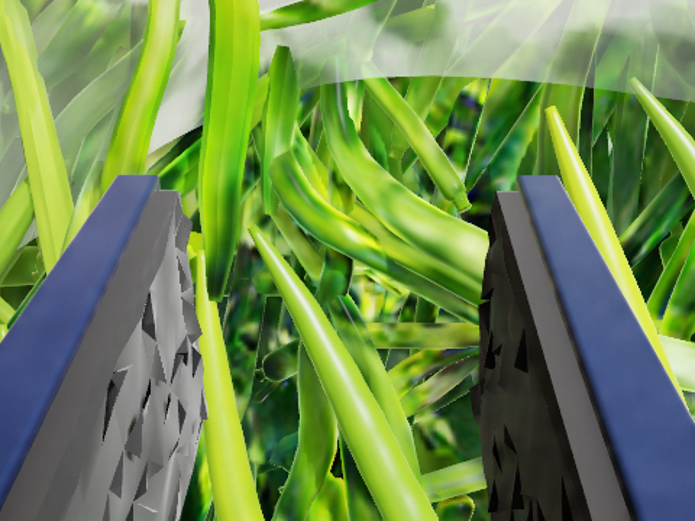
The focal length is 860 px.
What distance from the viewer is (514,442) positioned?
0.064 m

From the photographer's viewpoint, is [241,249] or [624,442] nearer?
[624,442]

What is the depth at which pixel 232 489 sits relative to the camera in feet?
0.672

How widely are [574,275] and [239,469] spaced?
158mm

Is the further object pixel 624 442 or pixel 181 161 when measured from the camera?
pixel 181 161

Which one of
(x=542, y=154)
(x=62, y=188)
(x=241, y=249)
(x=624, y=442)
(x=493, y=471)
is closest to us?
(x=624, y=442)

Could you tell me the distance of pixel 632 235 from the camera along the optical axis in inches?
8.17

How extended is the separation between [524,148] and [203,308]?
0.115 metres

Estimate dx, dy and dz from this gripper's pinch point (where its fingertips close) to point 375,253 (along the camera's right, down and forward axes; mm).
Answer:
(7, -6, 115)

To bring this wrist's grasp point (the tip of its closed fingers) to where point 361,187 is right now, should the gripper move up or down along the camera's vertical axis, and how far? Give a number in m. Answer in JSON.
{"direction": "up", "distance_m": 0.021}

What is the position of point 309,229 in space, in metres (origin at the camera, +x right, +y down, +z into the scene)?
(-0.009, -0.007, 0.198)

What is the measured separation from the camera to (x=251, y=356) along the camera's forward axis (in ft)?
0.889

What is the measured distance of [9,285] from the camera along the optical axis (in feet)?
0.965

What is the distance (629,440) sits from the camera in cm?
4.6

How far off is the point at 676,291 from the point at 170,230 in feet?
0.529

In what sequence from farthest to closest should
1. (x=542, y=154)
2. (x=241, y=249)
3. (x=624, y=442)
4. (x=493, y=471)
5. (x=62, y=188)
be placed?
(x=241, y=249) → (x=62, y=188) → (x=542, y=154) → (x=493, y=471) → (x=624, y=442)

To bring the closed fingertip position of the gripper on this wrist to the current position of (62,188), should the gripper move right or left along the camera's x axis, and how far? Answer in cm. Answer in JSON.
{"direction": "left", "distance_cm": 7.2}

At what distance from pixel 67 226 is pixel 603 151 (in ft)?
0.521

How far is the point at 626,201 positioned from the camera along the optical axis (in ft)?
0.795

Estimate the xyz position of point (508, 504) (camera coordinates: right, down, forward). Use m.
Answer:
(0.012, 0.019, 0.066)

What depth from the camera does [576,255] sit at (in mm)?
63

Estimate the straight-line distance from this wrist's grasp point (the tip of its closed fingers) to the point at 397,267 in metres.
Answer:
0.118

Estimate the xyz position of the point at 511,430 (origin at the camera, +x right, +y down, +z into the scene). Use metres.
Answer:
(0.012, 0.013, 0.064)

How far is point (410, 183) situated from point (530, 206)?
0.183m

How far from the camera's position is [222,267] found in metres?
0.204

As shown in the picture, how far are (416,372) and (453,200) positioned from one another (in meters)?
0.054
